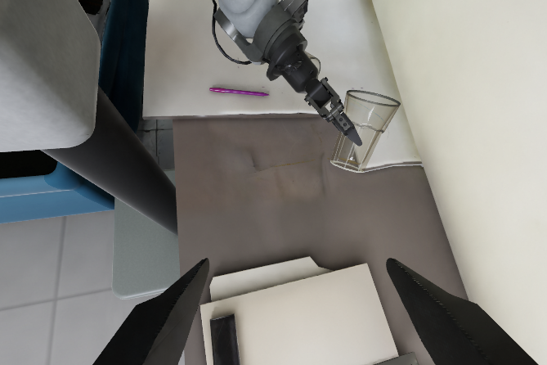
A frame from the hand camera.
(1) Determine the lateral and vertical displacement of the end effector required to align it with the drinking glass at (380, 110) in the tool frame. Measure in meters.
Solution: Move 0.143 m to the right and 0.067 m up.
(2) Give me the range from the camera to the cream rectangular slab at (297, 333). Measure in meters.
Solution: 0.379 m or so.
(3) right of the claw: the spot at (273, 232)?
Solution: Nope
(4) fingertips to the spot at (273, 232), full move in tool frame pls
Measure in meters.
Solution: Using the gripper's own axes, the move from the fingertips to the spot at (273, 232) is 0.022 m to the left, 0.169 m down and 0.300 m forward.
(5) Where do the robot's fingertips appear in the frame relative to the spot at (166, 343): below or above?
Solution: In the frame, the robot's fingertips are above the spot at (166, 343).
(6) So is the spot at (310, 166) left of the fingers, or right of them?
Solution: I'm going with right.
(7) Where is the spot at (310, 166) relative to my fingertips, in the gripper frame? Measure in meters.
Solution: The hand-frame displacement from the fingertips to the spot at (310, 166) is 0.065 m to the right, 0.059 m down and 0.422 m forward.
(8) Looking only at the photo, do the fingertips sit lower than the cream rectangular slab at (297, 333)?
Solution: Nope.
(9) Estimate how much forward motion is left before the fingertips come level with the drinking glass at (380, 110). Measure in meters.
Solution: Approx. 0.262 m.
